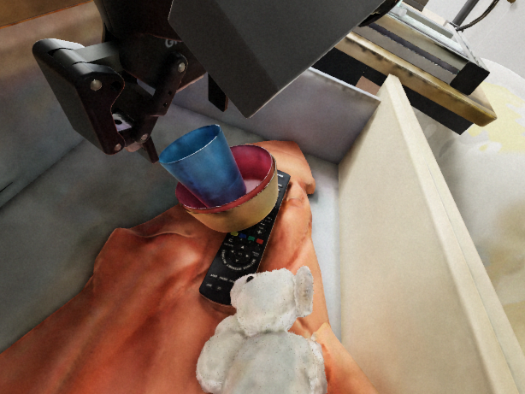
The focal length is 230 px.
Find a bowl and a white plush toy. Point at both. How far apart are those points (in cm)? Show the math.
Bowl: at (252, 208), depth ~ 24.5 cm
White plush toy: at (249, 362), depth ~ 15.6 cm
Difference in the image plane ~ 10.5 cm
Depth difference = 24.5 - 15.6 = 8.9 cm
Straight-line distance = sqrt(difference in the image plane**2 + depth difference**2) = sqrt(10.5**2 + 8.9**2) = 13.8 cm
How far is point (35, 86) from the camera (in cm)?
23.7
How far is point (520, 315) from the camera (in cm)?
45.8
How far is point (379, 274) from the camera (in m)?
0.248
